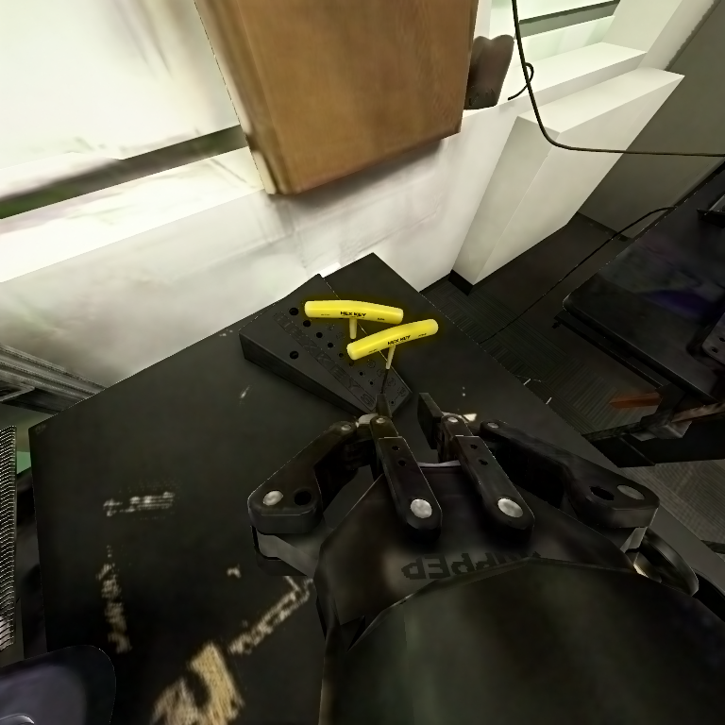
**The surface at (472,327) is how far from the camera? Measure in inches. Return JSON.**
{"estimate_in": 48}

**Find the depth of the surface at (432,378). Measure in inches. Return JSON.**
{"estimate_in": 11}

**please estimate depth for the surface at (436,20)
Measure in inches. Return JSON.**
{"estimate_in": 17}

**Depth estimate for the bar clamp at (668,423), please. Measure in inches. Return JSON.**
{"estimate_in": 12}

